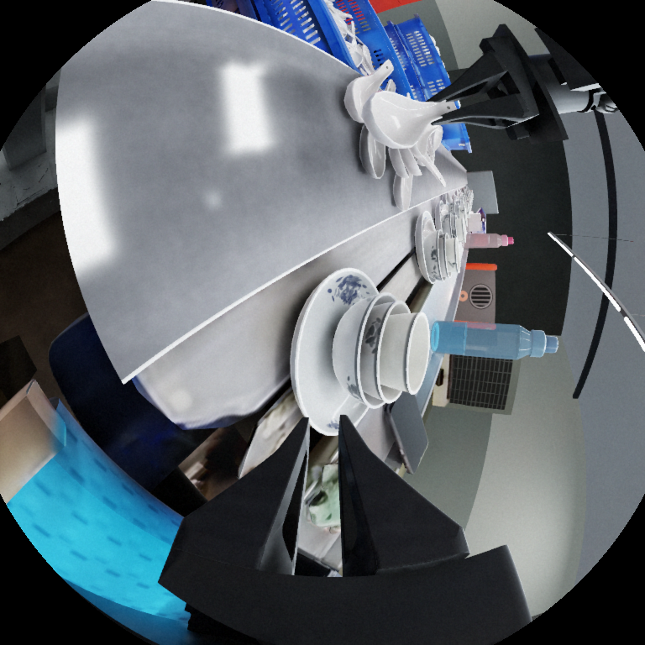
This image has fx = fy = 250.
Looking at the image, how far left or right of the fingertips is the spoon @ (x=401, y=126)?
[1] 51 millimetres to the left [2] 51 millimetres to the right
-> [2]
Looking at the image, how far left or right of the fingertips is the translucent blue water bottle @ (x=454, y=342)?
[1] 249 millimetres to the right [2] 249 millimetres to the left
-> [1]
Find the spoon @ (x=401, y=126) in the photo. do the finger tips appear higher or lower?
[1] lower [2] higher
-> [1]
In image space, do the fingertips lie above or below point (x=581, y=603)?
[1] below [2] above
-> [2]
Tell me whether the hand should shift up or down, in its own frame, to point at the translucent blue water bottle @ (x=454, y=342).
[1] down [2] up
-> [1]
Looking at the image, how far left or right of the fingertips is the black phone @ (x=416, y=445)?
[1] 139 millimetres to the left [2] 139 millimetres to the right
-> [2]
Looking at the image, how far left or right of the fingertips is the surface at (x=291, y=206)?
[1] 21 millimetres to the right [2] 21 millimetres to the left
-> [2]
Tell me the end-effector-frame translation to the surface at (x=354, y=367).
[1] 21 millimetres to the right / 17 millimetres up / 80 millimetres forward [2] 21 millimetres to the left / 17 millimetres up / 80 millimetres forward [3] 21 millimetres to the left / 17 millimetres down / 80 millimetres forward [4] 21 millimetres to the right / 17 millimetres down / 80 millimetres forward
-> [4]
